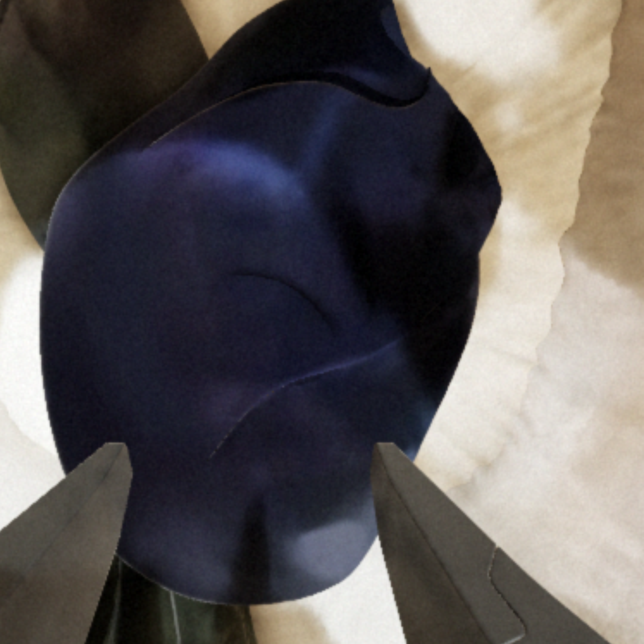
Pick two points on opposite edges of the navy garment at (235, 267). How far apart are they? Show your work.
Actual span: about 22.5 cm
Opposite edges: (64, 188), (456, 371)
Span in pixels = sqrt((456 - 64)^2 + (371 - 188)^2) = 433 px
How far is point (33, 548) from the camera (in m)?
0.074
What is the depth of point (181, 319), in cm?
21.6
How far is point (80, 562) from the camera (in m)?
0.085
